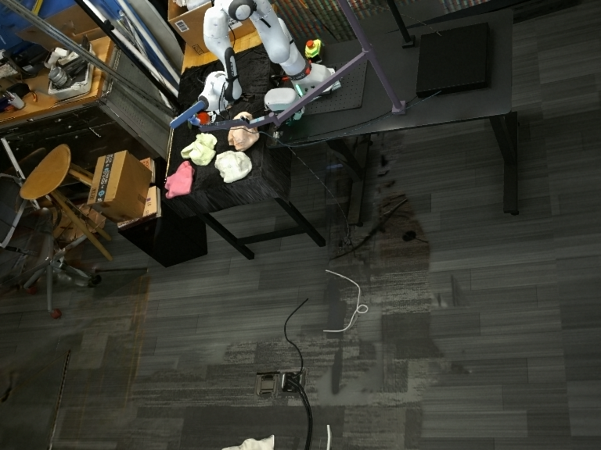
Q1. How far is the closed cardboard box at pixel column 127, row 194 from me, looking through this camera? Answer in centimeters. Just the number.
A1. 409

Q2. I'm wondering how far the tub at pixel column 78, row 87 is from the stool at pixel column 41, row 176. Answer in centimeters. Just the number.
A2. 66

Q3. Less than 260 cm from the camera: is that where the stool at pixel column 41, row 176 is?
A3. No.

Q4. what is distance of the metal rail at pixel column 154, row 101 to the camera
Answer in centimeters. Just the number.
A4. 452

Q5. depth of the tub at pixel column 78, row 87
Answer in centimeters. Just the number.
A5. 420

Q6. What distance is the surface at column 289, row 45 from the camera at? Answer in centimeters. Just the number.
A6. 325

